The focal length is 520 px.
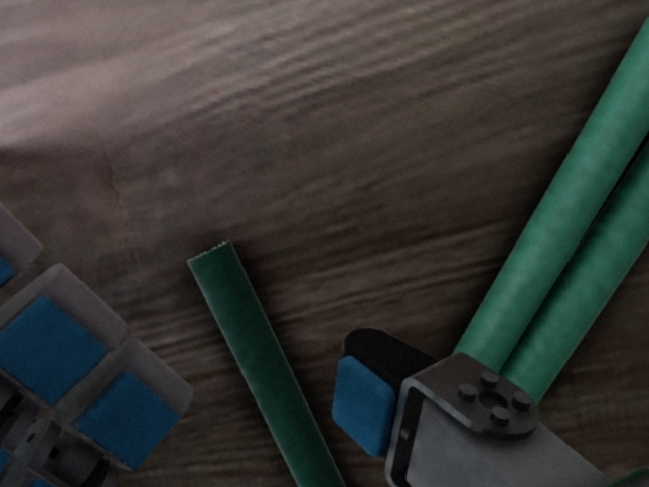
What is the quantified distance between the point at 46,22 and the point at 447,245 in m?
0.208

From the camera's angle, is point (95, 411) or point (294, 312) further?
point (294, 312)

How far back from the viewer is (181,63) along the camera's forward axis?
0.226m

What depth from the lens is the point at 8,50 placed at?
0.749 ft

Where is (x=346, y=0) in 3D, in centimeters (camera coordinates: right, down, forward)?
(0.9, -10.3, 22.0)

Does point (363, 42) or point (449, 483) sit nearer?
point (449, 483)

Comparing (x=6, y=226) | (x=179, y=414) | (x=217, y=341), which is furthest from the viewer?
(x=217, y=341)

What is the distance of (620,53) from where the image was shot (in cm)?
21.9

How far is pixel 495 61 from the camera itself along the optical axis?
0.725 feet

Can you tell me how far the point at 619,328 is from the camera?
234 millimetres

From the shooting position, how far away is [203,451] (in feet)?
0.822

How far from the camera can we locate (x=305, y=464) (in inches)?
8.97

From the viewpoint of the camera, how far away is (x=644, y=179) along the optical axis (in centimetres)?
20.9

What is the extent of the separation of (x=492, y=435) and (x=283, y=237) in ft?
0.469

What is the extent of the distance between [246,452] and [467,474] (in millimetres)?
163

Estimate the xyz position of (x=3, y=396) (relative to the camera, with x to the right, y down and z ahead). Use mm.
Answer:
(-81, 39, 123)

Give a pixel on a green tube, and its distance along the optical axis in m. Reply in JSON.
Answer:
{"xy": [220, 297], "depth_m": 0.219}

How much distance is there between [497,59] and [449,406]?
16.1 cm
